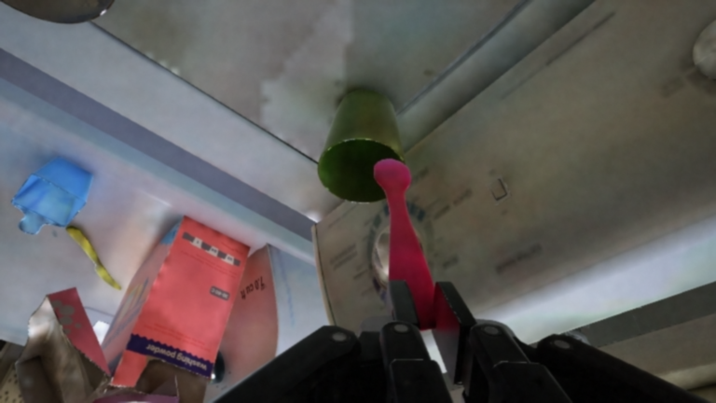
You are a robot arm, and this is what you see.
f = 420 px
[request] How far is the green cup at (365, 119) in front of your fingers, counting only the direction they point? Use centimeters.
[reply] 19.9 cm or so.
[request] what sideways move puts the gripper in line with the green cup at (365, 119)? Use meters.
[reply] That's 0.012 m to the left.
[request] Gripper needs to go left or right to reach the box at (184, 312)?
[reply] The answer is left.
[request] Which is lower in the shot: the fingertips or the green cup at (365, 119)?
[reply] In the shot, the fingertips appear lower than the green cup at (365, 119).
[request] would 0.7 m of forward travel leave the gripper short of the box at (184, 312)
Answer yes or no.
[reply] No
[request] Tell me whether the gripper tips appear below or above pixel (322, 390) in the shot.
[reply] The gripper tips appear above pixel (322, 390) in the shot.
